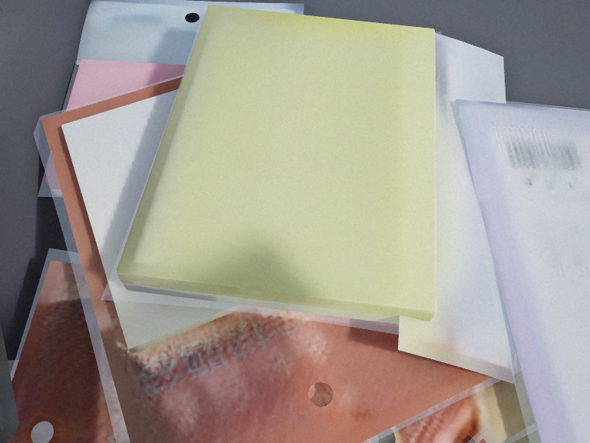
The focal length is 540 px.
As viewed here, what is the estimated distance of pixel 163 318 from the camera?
134 millimetres

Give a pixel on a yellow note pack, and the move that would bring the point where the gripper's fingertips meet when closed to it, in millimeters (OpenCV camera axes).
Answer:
(346, 212), offset (7, -12, 52)

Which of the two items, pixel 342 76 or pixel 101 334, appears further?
pixel 342 76

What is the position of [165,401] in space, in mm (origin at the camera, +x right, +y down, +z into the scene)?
(-30, 42, 126)

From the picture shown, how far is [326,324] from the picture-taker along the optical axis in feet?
0.45

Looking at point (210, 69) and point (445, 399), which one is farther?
point (210, 69)

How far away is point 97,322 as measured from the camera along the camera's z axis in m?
0.14

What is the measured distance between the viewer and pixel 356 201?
140mm

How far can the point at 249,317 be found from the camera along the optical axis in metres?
0.14

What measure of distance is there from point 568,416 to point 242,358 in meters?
0.08

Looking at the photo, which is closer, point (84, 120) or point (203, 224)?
point (203, 224)

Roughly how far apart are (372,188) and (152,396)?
0.247ft

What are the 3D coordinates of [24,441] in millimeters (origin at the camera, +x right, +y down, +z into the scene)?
(-69, 56, 137)

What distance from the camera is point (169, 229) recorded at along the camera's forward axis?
0.14 meters

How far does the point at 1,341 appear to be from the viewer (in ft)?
0.23

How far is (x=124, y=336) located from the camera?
13.5 cm

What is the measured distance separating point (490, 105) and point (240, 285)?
99mm

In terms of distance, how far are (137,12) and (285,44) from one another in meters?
0.07
